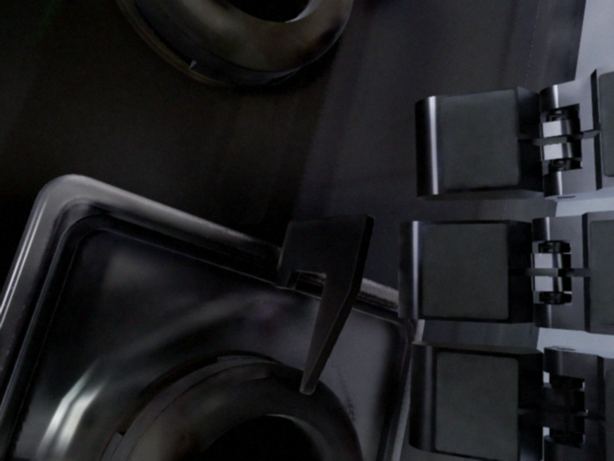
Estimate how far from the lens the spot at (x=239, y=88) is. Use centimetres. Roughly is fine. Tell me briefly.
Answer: The camera sees the spot at (x=239, y=88) at a depth of 24 cm.
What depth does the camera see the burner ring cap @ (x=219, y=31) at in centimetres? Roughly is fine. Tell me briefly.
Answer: The burner ring cap @ (x=219, y=31) sits 20 cm from the camera.
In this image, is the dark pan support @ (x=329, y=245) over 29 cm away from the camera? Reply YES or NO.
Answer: NO.
